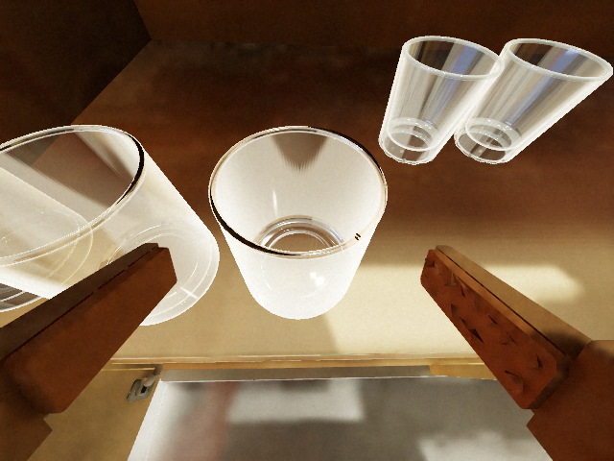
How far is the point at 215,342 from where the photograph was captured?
134mm

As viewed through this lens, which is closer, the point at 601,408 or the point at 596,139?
the point at 601,408

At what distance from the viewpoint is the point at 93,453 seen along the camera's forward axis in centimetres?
28.7

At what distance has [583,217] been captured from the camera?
19.8cm

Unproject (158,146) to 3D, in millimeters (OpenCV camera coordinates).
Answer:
(-158, -89, 229)

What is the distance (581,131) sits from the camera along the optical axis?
27.2 centimetres

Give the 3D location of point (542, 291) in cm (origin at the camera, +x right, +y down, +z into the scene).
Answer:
(17.4, 4.5, 15.9)

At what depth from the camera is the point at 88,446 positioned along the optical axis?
0.914 ft

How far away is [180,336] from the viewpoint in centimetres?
13.5

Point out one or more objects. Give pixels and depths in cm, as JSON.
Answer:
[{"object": "wooden cabinet", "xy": [442, 368], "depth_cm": 39.4}, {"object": "drinking glass", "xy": [295, 206], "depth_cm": 16.0}]

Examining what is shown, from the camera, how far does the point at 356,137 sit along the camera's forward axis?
249 mm

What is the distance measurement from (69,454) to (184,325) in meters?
0.311

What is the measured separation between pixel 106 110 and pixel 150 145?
0.097 meters

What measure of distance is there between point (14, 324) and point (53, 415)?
354 millimetres

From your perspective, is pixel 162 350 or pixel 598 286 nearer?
pixel 162 350

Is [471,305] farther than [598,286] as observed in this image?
No

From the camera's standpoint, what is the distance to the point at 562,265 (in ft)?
0.561

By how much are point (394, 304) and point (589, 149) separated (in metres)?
0.325
